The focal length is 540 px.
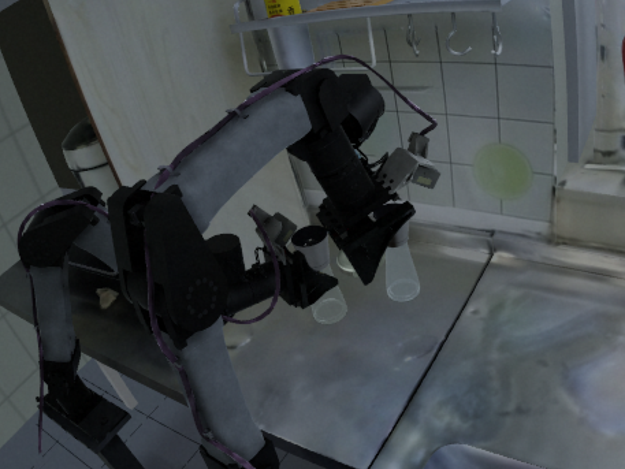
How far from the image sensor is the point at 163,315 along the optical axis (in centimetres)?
45.9

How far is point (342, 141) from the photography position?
1.990 ft

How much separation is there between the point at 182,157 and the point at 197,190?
0.125ft

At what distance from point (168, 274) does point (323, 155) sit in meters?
0.25

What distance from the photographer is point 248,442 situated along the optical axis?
566 millimetres

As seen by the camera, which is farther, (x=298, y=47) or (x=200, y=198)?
(x=298, y=47)

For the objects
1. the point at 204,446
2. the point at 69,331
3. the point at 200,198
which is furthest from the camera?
the point at 69,331

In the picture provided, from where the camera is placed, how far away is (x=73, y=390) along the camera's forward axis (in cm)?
86.9

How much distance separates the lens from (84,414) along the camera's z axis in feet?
2.92

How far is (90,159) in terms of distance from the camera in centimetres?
121.1

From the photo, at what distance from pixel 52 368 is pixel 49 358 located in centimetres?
2.0

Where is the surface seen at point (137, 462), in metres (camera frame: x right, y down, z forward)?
(-0.375, 0.471, 1.012)

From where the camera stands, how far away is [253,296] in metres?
0.84

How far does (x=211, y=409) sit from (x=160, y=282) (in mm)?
164

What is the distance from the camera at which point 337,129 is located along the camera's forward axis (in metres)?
0.60

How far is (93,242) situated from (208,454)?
34.5 cm

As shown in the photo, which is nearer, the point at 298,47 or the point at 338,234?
the point at 338,234

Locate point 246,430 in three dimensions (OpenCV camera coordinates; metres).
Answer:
(-0.075, 0.217, 0.566)

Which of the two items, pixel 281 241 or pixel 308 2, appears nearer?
pixel 281 241

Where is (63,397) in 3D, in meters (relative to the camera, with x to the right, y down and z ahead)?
(-0.452, 0.282, 0.861)

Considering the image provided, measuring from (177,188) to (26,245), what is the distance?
0.40 meters

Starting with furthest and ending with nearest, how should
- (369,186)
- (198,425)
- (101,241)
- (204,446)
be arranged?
(101,241) → (369,186) → (204,446) → (198,425)

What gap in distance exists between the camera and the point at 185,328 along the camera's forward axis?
45.2 cm
